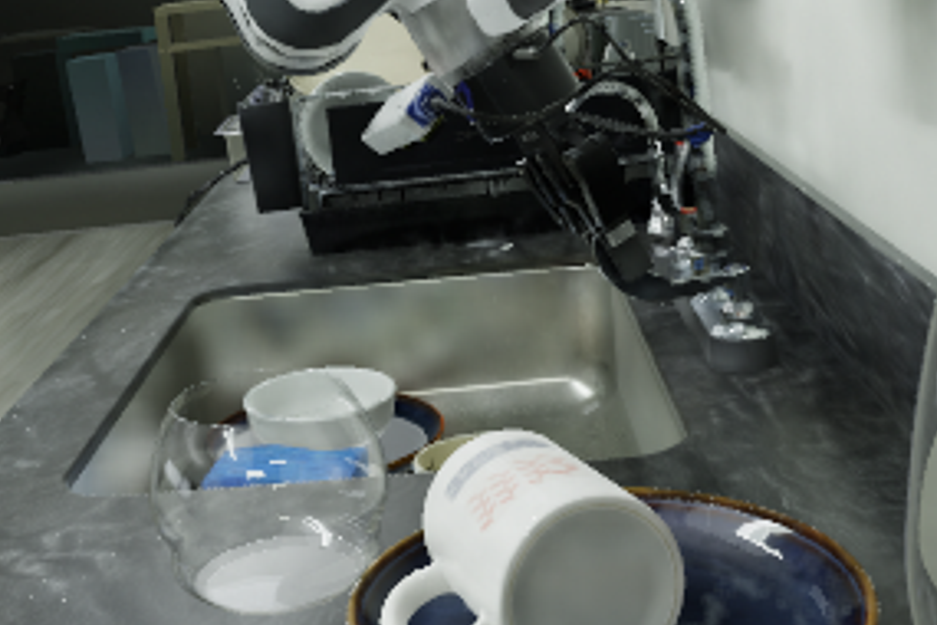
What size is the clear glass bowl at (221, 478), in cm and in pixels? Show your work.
True size ≈ 11.8 cm
Opposite edges: (147, 491), (387, 491)
Size in the image = 387 - 147 = 240 px
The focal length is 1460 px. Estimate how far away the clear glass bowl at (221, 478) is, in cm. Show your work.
Depth = focal length × true size / size in the image = 1460 × 11.8 / 240 = 71.8 cm
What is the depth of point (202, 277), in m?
1.471
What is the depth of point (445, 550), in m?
0.633
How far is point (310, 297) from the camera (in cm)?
141.2
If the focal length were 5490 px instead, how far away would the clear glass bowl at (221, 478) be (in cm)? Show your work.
Depth = focal length × true size / size in the image = 5490 × 11.8 / 240 = 269.9 cm
